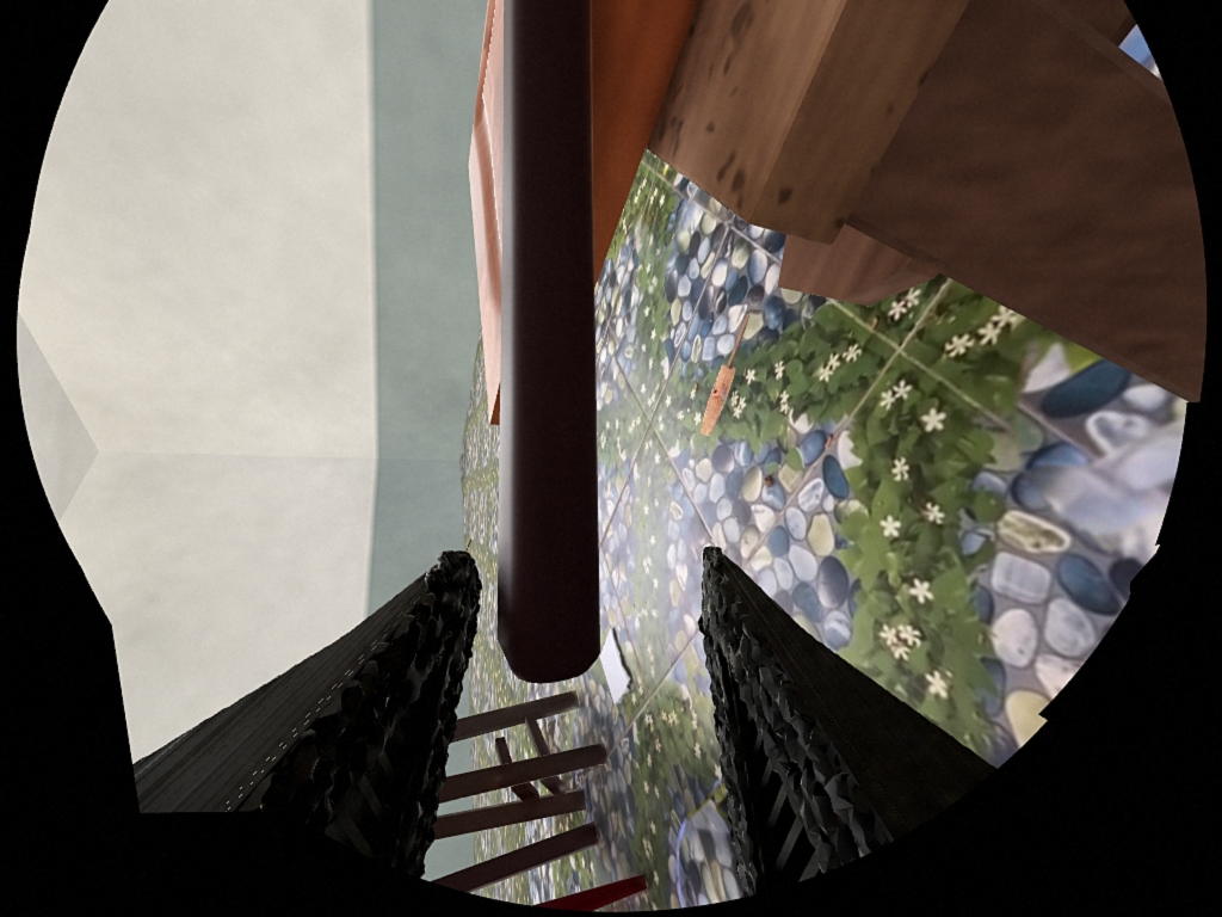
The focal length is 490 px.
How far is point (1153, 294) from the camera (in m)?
0.10
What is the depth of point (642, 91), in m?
0.10
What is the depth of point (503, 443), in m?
0.09
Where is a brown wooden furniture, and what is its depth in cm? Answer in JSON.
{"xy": [523, 788], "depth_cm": 116.7}
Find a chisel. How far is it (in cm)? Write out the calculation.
Location: (711, 418)
Edges: (705, 434), (746, 314)
Apparent size = √((746 − 705)² + (434 − 314)²) = 127 px
True size ≈ 19.3 cm
Distance from the camera = focal length × true size / apparent size = 490 × 19.3 / 127 = 74.5 cm
